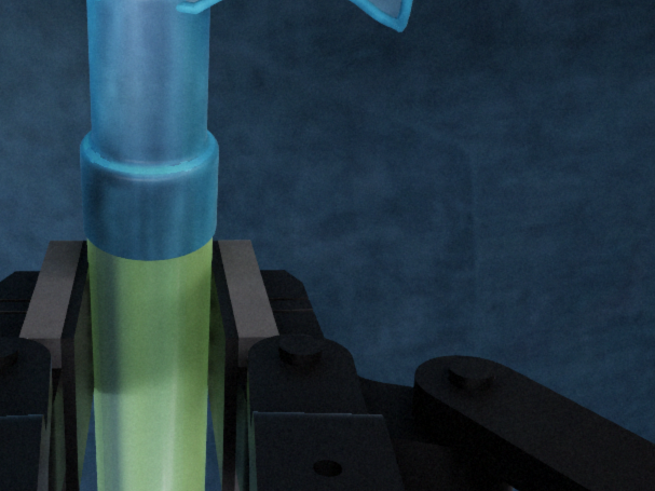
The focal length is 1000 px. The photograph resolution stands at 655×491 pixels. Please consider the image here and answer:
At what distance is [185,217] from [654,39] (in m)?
0.153

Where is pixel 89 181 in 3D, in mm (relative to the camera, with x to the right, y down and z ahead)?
(-31, -8, 130)

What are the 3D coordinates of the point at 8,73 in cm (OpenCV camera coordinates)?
(-7.4, -3.9, 22.3)

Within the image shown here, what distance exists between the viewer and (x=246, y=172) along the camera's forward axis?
247 mm

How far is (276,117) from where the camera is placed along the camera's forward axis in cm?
24.0

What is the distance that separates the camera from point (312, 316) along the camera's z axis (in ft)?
0.452

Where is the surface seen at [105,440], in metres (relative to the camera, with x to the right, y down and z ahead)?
(-0.034, 0.030, 0.154)

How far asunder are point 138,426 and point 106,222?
0.115 ft

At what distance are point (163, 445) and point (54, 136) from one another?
107 mm

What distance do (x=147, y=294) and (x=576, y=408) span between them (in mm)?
58

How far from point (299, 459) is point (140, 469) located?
74mm

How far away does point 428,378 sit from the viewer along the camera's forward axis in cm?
11.3

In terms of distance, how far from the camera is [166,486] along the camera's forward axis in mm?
156

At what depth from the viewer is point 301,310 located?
5.51 inches

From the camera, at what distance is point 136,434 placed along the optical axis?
150 millimetres

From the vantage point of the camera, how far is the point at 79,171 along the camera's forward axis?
240 millimetres

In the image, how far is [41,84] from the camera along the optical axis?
0.226 m
